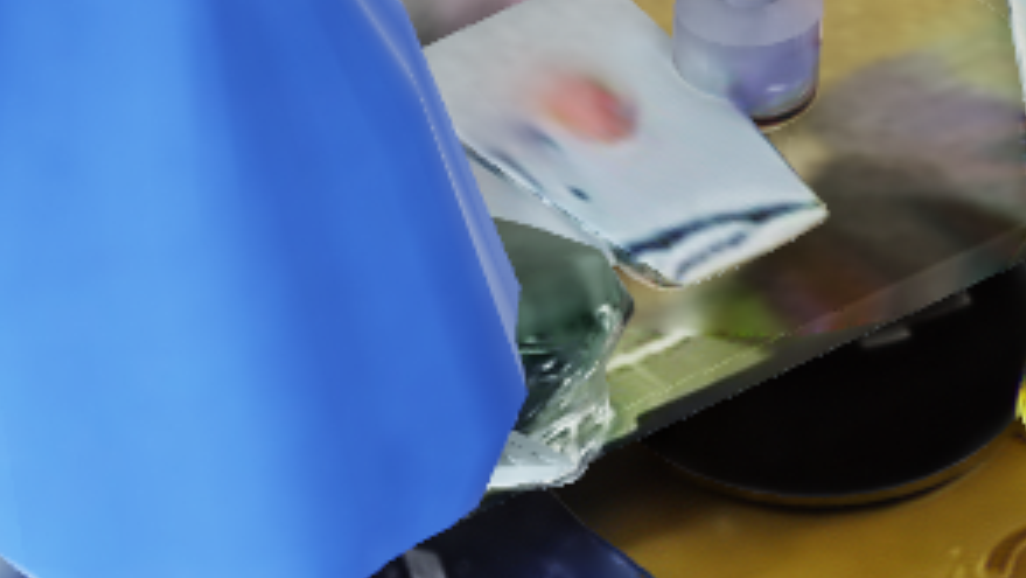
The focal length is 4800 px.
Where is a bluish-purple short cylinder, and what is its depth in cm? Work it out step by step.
Location: (740, 40)
Edges: (673, 47), (822, 47)
Size in the image = 822 - 673 = 149 px
Physical size: about 7.9 cm
Distance from the camera = focal length * physical size / size in the image = 4800 * 7.9 / 149 = 254.5 cm
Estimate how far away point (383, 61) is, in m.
1.818
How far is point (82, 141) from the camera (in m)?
1.772
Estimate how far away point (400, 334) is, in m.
1.834
